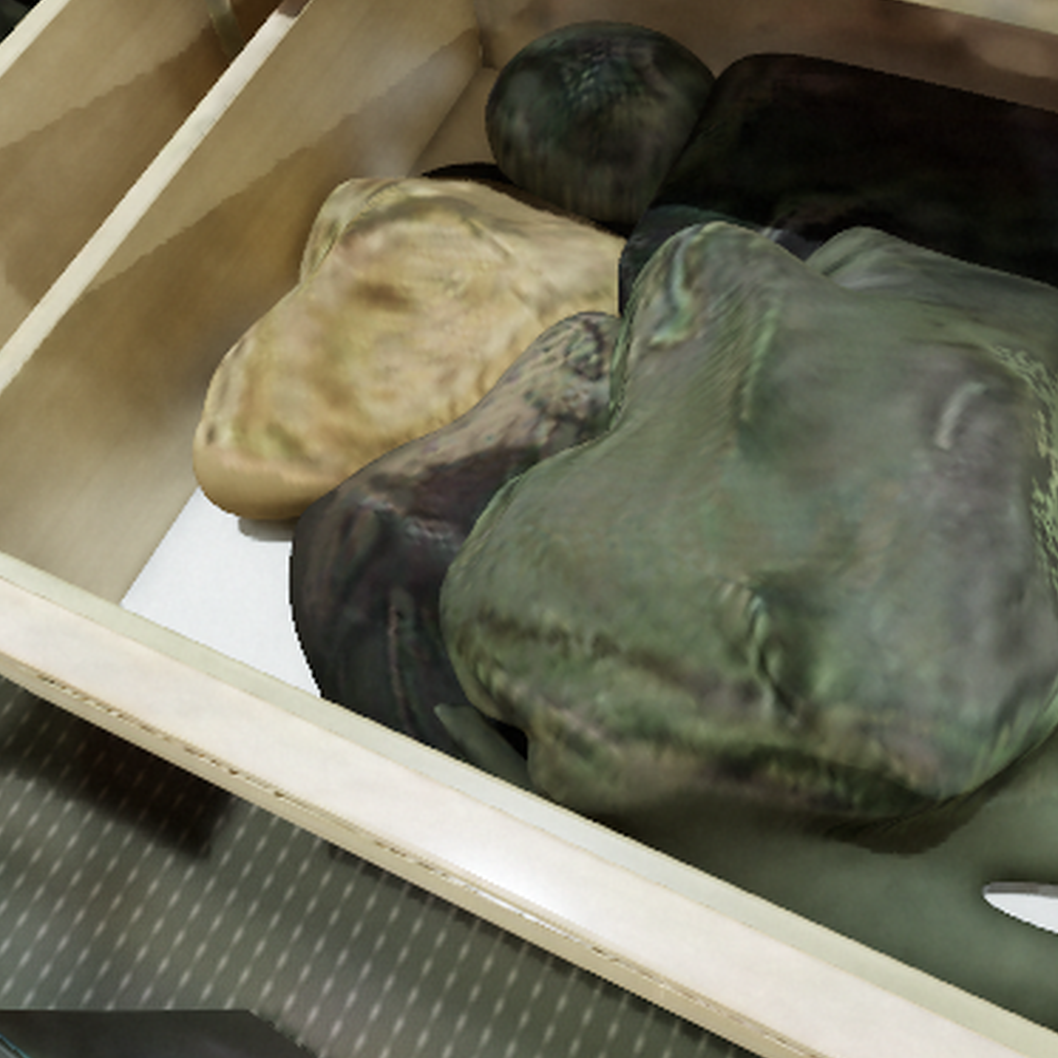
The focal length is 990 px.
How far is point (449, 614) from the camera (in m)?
0.312
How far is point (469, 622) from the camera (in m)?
0.304
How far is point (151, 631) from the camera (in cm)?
31.9
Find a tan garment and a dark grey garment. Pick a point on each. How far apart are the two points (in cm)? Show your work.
Tan garment: at (449, 253), depth ≈ 44.9 cm
Dark grey garment: at (551, 117), depth ≈ 48.9 cm
Offset in the image plane ≈ 9.3 cm
Depth offset = 48.9 − 44.9 = 4.0 cm
Distance = √(offset in the image plane² + depth offset²) = √(9.3² + 4.0²) = 10.1 cm
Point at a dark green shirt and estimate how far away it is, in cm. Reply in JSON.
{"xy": [928, 466], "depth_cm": 27.0}
